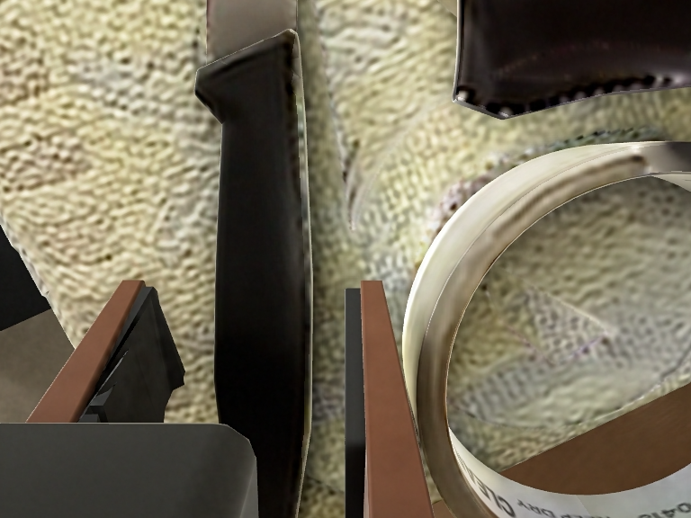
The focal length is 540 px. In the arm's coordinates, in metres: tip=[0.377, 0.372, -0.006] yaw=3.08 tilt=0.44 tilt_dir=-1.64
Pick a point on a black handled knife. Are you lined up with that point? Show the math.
Black handled knife: at (276, 252)
Going straight down, the gripper lands at: (262, 324)
Gap right in the picture ≈ 0.004 m
Gap up in the picture ≈ 0.016 m
Picture right, in the arm's axes = (cos(yaw), sin(yaw)) = (cos(3.08), sin(3.08)) = (-0.998, 0.062)
Picture up, in the arm's axes = (-sin(yaw), cos(yaw)) = (-0.062, -0.998)
Move = gap right · picture right + gap up · picture up = 0.004 · (-0.998, 0.062) + 0.016 · (-0.062, -0.998) = (-0.005, -0.016) m
Goal = tip + move = (0.377, 0.372) + (-0.005, -0.016) = (0.372, 0.356) m
Distance to move = √((-0.005)² + (-0.016)²) = 0.017 m
Lined up (within 0.02 m)? 0.017 < 0.02, so yes
